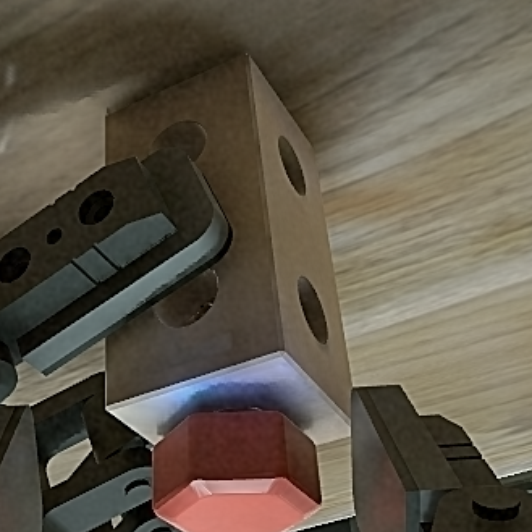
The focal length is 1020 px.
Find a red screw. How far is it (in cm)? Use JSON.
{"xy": [261, 489], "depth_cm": 14.4}
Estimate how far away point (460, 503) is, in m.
0.111
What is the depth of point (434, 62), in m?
0.183
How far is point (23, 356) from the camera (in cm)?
15.8
